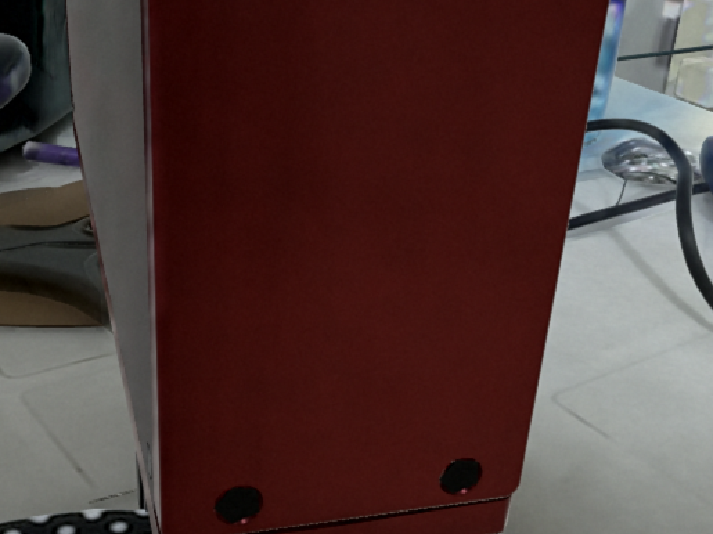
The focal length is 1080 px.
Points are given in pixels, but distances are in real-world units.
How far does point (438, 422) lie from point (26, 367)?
0.848ft

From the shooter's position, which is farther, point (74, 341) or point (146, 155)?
point (74, 341)

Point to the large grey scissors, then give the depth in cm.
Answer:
(78, 277), 38.3 cm

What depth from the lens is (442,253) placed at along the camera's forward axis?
11.2 centimetres

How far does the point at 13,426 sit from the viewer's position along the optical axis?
1.059 feet

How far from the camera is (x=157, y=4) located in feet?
0.308

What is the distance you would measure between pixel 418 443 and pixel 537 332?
0.061 feet

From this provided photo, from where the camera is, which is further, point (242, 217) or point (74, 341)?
point (74, 341)

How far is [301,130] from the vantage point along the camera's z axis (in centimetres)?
10.2

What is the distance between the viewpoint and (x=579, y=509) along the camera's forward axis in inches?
11.67

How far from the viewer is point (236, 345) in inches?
4.35

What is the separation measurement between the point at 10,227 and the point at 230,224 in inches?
13.03

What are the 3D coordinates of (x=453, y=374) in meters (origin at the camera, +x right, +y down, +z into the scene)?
(0.011, 0.012, 0.120)

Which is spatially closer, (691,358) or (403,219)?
(403,219)

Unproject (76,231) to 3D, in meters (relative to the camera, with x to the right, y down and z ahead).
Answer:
(-0.104, -0.013, 0.413)

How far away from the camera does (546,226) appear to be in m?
0.115

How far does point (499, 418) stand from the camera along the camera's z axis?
12.5 cm

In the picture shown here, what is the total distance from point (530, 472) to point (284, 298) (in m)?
0.218
